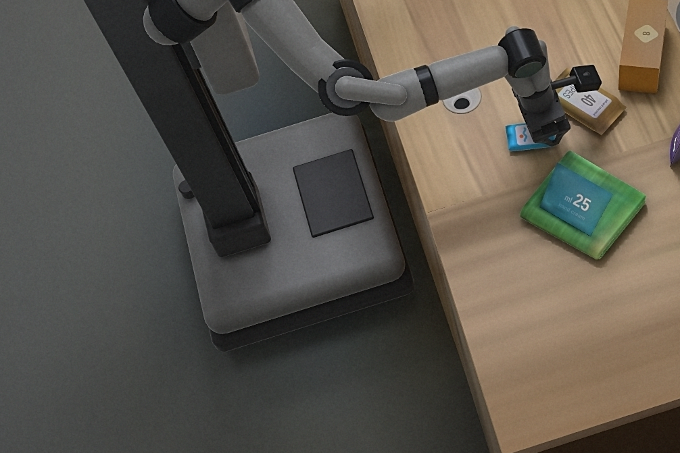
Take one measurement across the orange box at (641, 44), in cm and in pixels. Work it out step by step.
Actual size ≈ 7.0 cm
Edges: (622, 42), (662, 47)
Size in pixels = √((662 − 622)² + (47 − 42)²) = 40 px
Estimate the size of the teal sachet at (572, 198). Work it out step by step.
Actual size ≈ 10.7 cm
Edges: (548, 184), (601, 215)
Size in pixels = √((601 − 548)² + (215 − 184)²) = 61 px
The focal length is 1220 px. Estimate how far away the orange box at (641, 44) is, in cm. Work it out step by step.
Depth = focal length × actual size / size in pixels = 1220 × 7.0 / 40 = 213.5 cm
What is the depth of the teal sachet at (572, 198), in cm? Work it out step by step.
Depth = focal length × actual size / size in pixels = 1220 × 10.7 / 61 = 214.0 cm
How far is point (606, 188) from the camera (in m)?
2.069
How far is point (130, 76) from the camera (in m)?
2.224
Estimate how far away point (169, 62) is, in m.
2.221
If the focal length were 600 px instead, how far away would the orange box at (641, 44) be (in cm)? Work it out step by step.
Depth = focal length × actual size / size in pixels = 600 × 7.0 / 40 = 105.0 cm
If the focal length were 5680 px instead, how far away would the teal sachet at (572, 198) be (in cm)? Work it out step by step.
Depth = focal length × actual size / size in pixels = 5680 × 10.7 / 61 = 996.3 cm
